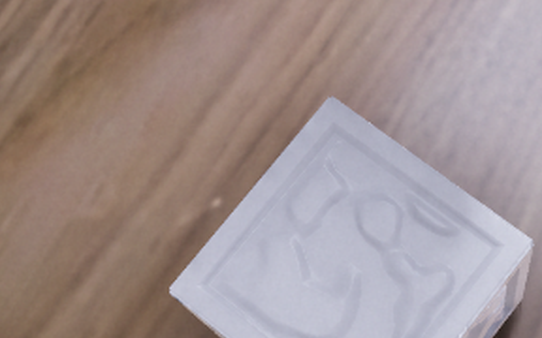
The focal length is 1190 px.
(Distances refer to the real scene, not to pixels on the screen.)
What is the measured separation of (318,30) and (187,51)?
35mm

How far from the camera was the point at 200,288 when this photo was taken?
9.28 inches

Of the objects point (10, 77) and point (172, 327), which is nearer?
point (172, 327)

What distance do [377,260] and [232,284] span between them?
29 mm

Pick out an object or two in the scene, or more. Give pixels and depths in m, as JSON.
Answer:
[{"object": "white cube", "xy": [350, 231], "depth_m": 0.235}]

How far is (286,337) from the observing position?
231mm

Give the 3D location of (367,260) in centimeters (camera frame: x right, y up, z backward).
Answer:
(1.9, -1.8, -23.3)

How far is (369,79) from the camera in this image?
30.1 centimetres

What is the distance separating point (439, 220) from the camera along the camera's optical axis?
0.763 feet

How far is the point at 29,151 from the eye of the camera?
30.9 cm

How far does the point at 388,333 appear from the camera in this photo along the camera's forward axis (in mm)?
228

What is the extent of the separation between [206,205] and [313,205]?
0.212 feet

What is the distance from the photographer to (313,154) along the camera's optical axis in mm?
241

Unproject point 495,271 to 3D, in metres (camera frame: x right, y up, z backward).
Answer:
(0.044, -0.020, -0.227)

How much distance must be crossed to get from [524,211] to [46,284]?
119 mm

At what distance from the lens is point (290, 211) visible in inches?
9.37
